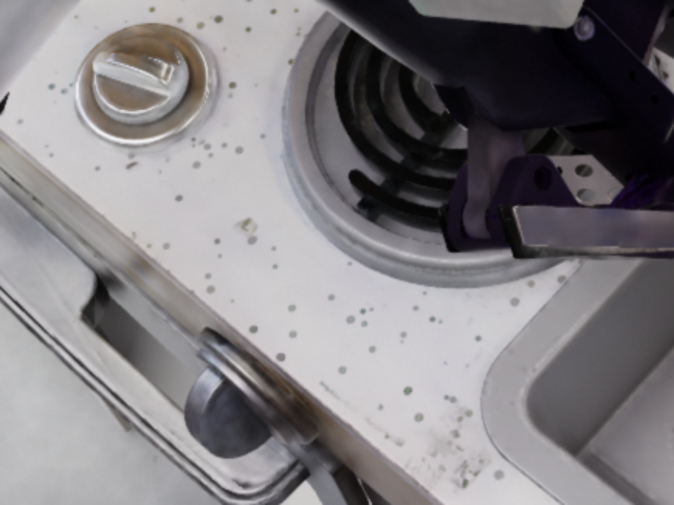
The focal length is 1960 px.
What's the distance to the hob knob at column 140, row 96 from the camera position?
A. 158 mm B. 717 mm C. 337 mm D. 74 mm
B
Which is further into the scene, point column 244, row 180 or point column 541, row 118?
A. point column 244, row 180 B. point column 541, row 118
A
Which is the more distant of point column 538, row 332 and point column 557, row 64?
A. point column 557, row 64 B. point column 538, row 332
B
Is point column 402, row 56 set back farther from the camera than point column 293, row 304?
A. No B. Yes
A
